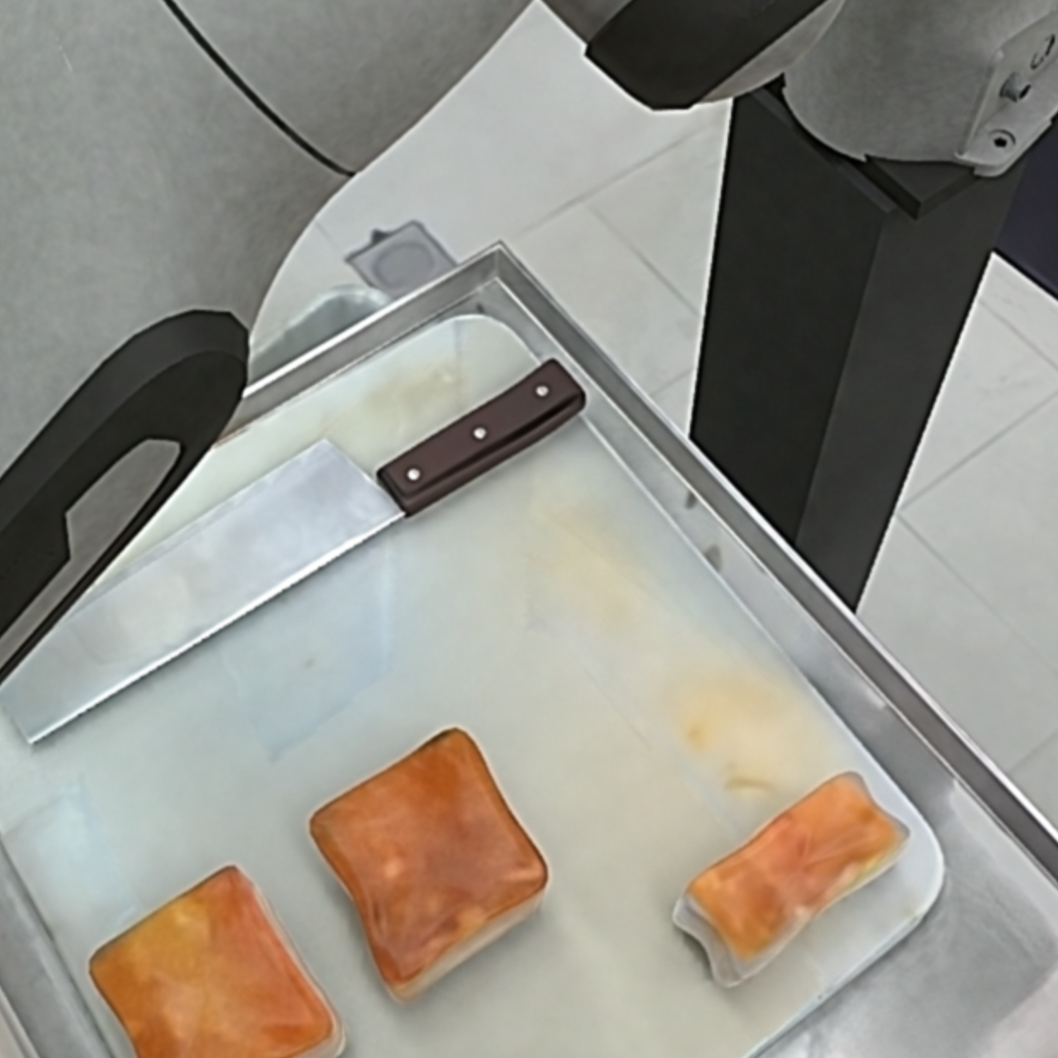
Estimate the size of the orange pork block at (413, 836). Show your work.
Physical size ≈ 8.6 cm
Opposite edges: (376, 773), (480, 950)
Apparent size = sqrt((480 - 376)^2 + (950 - 773)^2) = 205 px
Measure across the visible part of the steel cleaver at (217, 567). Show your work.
Physical size ≈ 32.0 cm
Opposite edges: (0, 698), (560, 363)
Apparent size = sqrt((560 - 0)^2 + (698 - 363)^2) = 653 px
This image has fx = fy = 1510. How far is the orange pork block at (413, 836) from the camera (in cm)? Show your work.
Distance from the camera = focal length * physical size / apparent size = 1510 * 8.6 / 205 = 63.3 cm
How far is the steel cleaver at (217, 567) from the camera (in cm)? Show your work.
Distance from the camera = focal length * physical size / apparent size = 1510 * 32.0 / 653 = 74.0 cm
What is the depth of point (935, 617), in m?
1.68
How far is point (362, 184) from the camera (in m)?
2.03
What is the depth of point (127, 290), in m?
0.40
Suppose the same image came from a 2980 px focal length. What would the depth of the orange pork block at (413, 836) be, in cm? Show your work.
Distance from the camera = focal length * physical size / apparent size = 2980 * 8.6 / 205 = 125.0 cm
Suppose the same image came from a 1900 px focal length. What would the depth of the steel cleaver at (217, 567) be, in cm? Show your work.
Distance from the camera = focal length * physical size / apparent size = 1900 * 32.0 / 653 = 93.1 cm
